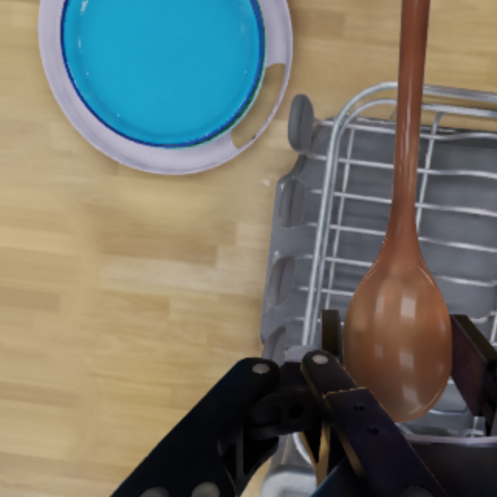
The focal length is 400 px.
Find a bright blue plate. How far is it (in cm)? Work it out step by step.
Position in the image: (183, 30)
Opposite edges: (66, 58), (260, 58)
Size in pixels = 260 - 66 = 194 px
True size ≈ 17.6 cm
Distance = focal length · true size / size in pixels = 400 · 17.6 / 194 = 36.3 cm
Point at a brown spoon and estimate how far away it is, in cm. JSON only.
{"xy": [400, 361], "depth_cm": 16.2}
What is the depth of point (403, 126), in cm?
16.3
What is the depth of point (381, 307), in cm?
16.5
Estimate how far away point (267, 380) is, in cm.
11.0
